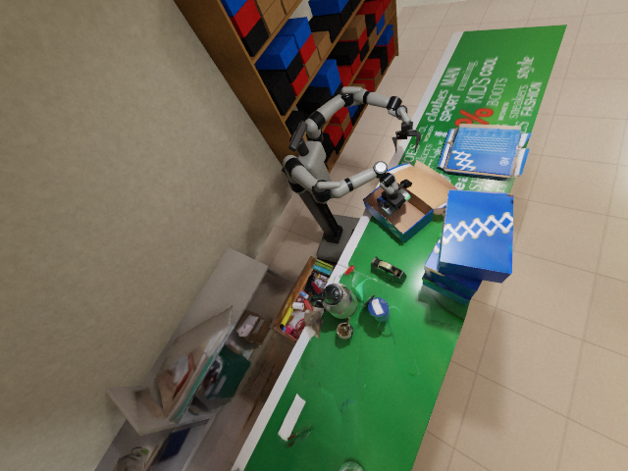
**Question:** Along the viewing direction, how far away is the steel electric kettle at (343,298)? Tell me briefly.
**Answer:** Roughly 1.18 m from the viewpoint.

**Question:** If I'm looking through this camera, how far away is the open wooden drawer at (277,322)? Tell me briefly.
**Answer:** About 1.49 m.

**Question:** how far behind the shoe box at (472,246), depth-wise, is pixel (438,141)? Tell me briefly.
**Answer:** Roughly 0.67 m farther from the camera.

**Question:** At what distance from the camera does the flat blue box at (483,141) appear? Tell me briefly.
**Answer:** Roughly 1.48 m.

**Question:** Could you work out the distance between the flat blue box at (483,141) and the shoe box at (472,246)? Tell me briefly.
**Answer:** About 0.89 m.

